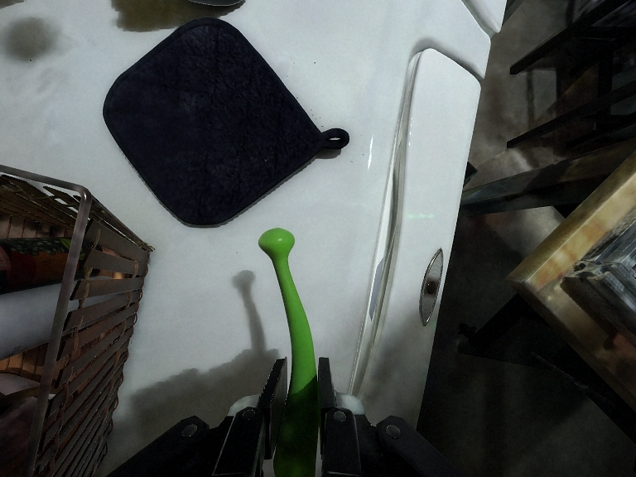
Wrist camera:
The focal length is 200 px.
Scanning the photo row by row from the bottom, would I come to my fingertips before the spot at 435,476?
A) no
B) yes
A

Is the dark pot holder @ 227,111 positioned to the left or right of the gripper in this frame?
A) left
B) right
A

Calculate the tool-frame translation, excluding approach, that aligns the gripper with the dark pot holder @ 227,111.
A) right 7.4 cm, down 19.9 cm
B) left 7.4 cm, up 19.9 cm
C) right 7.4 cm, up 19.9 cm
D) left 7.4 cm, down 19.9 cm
B

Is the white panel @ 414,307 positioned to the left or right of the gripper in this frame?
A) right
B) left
A

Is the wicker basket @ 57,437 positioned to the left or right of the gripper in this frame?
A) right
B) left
B

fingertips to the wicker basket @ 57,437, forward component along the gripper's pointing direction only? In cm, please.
0.6 cm

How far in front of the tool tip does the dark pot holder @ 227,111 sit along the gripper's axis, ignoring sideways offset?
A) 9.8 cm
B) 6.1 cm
B

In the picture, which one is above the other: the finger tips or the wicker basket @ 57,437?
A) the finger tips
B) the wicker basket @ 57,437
A

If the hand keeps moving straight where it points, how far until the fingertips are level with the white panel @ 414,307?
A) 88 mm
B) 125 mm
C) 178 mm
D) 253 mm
B

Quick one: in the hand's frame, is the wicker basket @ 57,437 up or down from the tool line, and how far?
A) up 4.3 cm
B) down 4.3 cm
B

